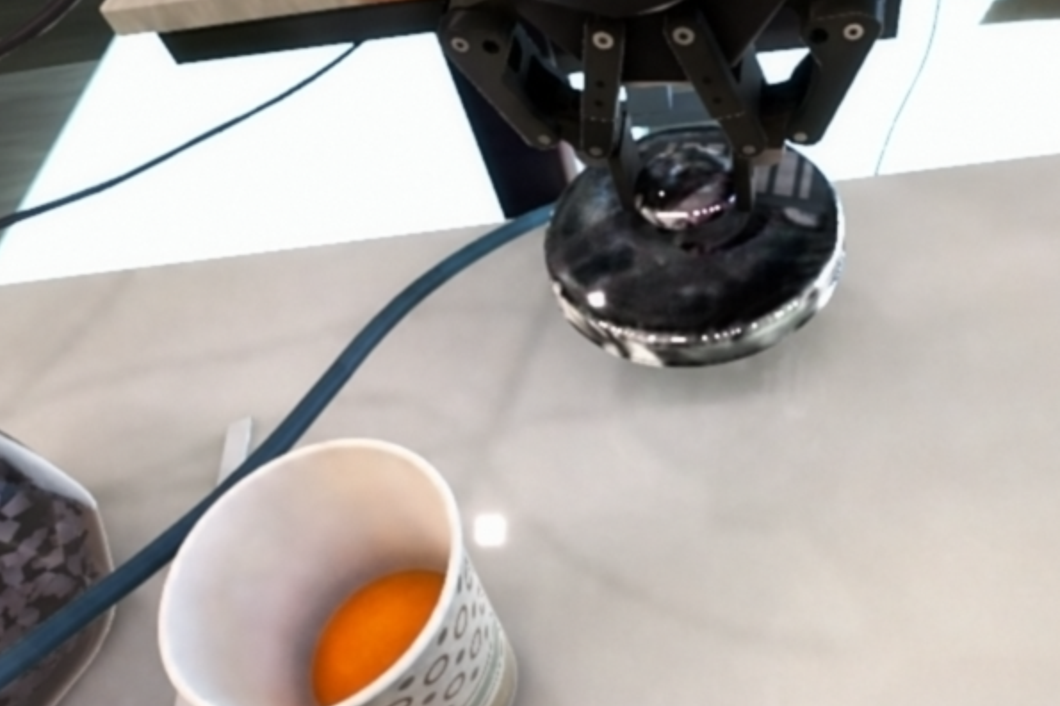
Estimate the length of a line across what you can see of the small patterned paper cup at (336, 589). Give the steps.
Actual span ≈ 9.7 cm
Edges: (174, 560), (496, 619)
Span in the image = √((496 − 174)² + (619 − 560)²) = 327 px
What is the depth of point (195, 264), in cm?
48.4
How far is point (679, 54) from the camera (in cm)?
24.7
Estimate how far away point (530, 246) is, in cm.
45.4
